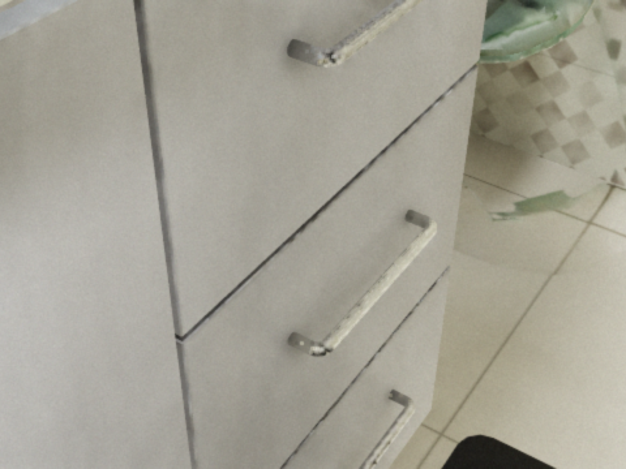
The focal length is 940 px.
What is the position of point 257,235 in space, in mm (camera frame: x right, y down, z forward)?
(-32, 0, 544)

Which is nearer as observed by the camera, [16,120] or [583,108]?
[16,120]

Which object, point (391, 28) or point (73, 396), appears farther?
point (391, 28)

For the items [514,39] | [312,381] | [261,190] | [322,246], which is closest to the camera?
[261,190]

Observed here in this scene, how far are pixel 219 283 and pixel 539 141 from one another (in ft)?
3.975

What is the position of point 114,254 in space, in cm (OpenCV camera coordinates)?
(-9.1, 0.9, 43.4)

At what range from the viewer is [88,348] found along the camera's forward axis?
0.444 m

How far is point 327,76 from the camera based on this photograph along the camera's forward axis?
0.545 meters

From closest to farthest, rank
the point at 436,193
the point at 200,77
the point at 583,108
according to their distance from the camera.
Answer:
the point at 200,77 < the point at 436,193 < the point at 583,108

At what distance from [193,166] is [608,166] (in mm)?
1256

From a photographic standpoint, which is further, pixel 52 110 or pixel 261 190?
pixel 261 190

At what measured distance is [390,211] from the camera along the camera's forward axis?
0.709 meters

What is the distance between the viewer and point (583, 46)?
149.0 centimetres

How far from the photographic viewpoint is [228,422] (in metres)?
0.604

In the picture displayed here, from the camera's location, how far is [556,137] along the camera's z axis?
1.612 meters

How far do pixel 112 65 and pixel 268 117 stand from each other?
13.3cm

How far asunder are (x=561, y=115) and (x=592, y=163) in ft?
0.331

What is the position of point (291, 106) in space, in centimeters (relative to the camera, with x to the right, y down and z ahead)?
(-1.2, -7.1, 52.2)

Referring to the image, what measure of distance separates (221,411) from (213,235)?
0.459ft

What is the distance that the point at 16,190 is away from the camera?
0.366 metres

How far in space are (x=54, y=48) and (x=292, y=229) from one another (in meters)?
0.250

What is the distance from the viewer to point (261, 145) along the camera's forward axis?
51.0 cm

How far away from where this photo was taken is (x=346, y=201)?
63.2 cm
